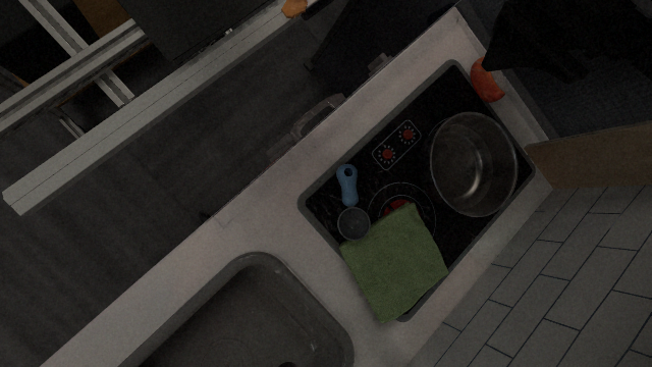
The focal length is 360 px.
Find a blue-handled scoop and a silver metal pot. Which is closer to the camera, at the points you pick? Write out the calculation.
Blue-handled scoop: pixel (358, 220), depth ≈ 40.9 cm
Silver metal pot: pixel (451, 172), depth ≈ 45.4 cm
Depths: 40.9 < 45.4
Answer: blue-handled scoop
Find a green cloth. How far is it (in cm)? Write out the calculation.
Location: (396, 251)
Edges: (373, 222), (418, 299)
Span in the image = √((418 - 373)² + (299 - 222)²) = 89 px
Physical span ≈ 10.5 cm
Depth = focal length × physical span / span in the image = 360 × 10.5 / 89 = 42.5 cm
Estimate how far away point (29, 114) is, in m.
0.331
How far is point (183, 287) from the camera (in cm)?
36.4
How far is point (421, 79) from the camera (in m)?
0.455
